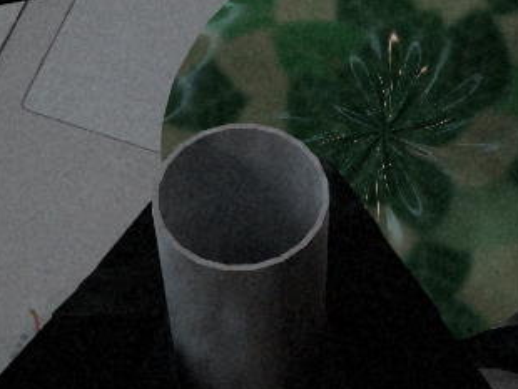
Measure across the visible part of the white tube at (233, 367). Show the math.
Physical size ≈ 1.1 cm
Opposite edges: (177, 367), (322, 367)
Size in pixels = 322 - 177 = 145 px
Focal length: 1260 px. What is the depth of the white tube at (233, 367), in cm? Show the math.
Distance = focal length × physical size / size in pixels = 1260 × 1.1 / 145 = 9.6 cm
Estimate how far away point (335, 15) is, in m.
0.27
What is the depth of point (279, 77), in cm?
26.8
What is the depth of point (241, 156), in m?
0.09
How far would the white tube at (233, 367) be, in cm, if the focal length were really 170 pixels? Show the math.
Distance = focal length × physical size / size in pixels = 170 × 1.1 / 145 = 1.3 cm
